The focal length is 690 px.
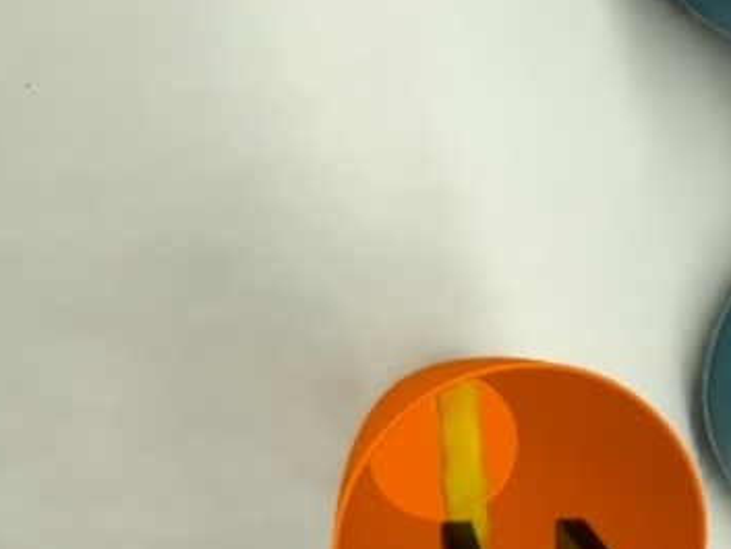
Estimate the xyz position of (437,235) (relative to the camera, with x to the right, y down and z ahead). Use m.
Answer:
(0.022, -0.011, 0.212)

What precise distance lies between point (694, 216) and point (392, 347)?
0.103 meters

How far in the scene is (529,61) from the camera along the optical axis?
0.213 metres

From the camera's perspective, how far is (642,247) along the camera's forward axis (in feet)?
0.716

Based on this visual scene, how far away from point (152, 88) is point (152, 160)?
0.020 m

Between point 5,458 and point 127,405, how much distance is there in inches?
1.54

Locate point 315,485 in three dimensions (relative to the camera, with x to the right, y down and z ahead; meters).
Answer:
(-0.016, 0.066, 0.211)

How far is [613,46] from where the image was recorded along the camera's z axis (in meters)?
0.215

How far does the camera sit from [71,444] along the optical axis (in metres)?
0.203

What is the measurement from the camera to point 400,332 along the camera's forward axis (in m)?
0.212

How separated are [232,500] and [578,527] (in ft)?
0.351

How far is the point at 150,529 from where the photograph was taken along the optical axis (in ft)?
0.676

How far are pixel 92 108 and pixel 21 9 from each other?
0.031 metres

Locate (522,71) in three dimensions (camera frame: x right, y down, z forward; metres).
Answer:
(0.047, -0.059, 0.213)

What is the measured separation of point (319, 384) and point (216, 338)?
3.4 cm

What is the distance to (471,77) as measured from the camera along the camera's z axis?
212mm

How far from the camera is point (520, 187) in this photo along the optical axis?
214mm

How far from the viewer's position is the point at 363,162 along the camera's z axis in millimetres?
209
